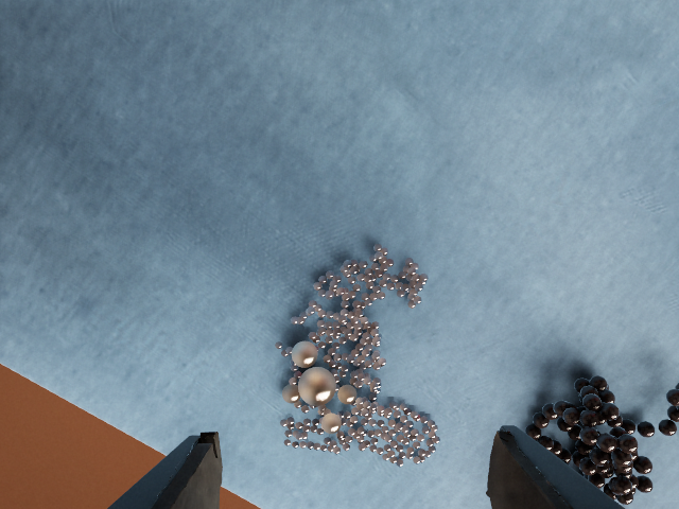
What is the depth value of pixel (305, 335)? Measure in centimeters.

11.8 centimeters

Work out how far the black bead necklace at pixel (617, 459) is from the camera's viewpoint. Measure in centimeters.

10.6 centimeters

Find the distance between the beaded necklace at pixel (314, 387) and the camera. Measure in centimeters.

11.5 centimeters

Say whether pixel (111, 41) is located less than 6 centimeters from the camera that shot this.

no

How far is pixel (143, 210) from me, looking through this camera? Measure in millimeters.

110 millimeters

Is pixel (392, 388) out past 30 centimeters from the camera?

no

